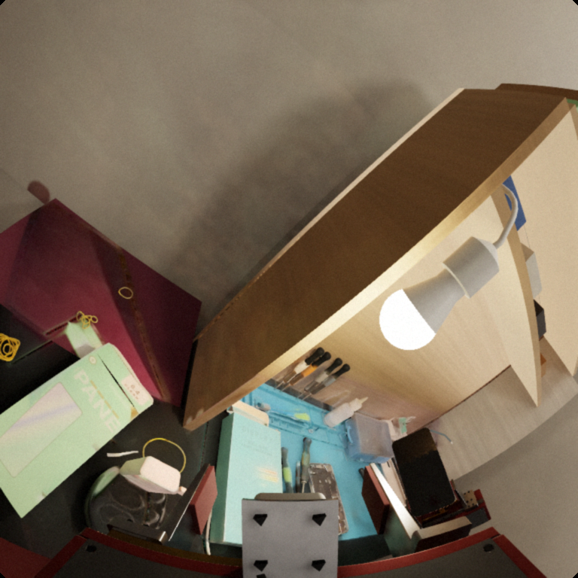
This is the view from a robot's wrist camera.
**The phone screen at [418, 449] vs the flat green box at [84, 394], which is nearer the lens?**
The flat green box.

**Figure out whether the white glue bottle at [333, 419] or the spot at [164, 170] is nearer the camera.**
The spot at [164, 170].

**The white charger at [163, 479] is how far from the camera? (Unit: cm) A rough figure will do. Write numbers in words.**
Twenty centimetres.

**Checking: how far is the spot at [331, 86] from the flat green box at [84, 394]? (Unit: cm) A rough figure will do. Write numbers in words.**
Fifty-seven centimetres.

